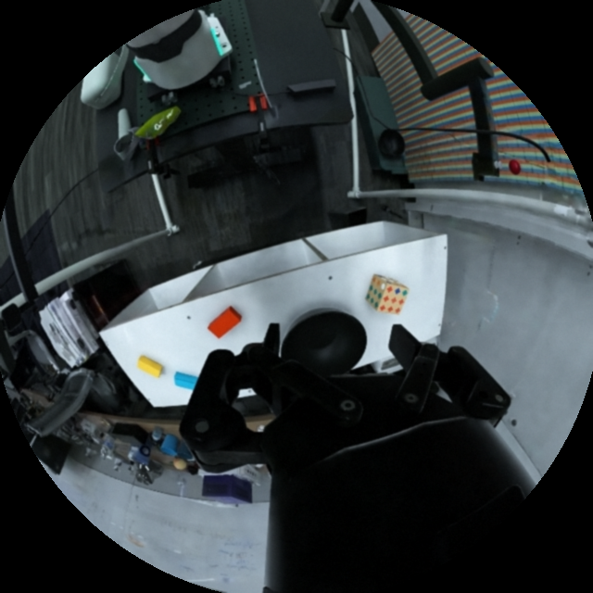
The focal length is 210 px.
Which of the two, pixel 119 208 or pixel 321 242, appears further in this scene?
pixel 119 208

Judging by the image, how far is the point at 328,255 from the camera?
694 millimetres

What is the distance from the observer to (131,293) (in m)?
1.06

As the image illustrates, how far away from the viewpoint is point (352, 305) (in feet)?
1.42

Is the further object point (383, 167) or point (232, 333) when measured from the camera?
point (383, 167)

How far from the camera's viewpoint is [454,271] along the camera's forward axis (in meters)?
0.97

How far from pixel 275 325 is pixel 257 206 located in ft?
3.60

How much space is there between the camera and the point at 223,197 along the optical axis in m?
1.04

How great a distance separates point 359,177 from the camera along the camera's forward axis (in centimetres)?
107.6

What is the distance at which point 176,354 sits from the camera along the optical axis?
430 mm

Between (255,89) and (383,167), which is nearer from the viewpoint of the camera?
(255,89)

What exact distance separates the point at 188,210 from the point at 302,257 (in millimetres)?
820

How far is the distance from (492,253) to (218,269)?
1176mm

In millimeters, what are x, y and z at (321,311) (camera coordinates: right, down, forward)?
(42, 26, 357)

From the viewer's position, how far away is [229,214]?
1.08 m

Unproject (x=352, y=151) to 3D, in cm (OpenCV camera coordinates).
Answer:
(33.0, -85.3, 100.5)

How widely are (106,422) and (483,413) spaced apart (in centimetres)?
137.7
